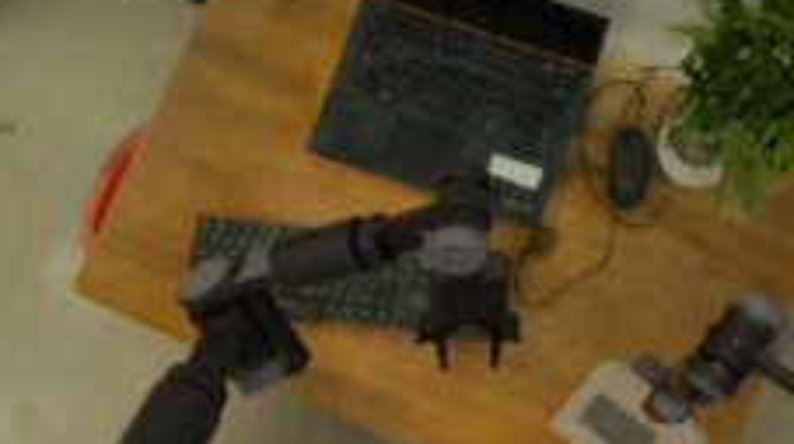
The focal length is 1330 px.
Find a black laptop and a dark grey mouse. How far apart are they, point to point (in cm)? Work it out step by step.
Black laptop: pixel (386, 75), depth ≈ 182.4 cm
Dark grey mouse: pixel (631, 169), depth ≈ 176.3 cm
Offset across the image ≈ 35.0 cm
Depth offset = 182.4 - 176.3 = 6.1 cm
Distance = sqrt(offset across the image^2 + depth offset^2) = sqrt(35.0^2 + 6.1^2) = 35.5 cm
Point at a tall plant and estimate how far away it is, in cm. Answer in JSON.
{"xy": [690, 155], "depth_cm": 168.0}
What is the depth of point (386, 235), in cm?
132.8
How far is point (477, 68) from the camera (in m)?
1.81
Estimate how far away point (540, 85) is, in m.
1.79
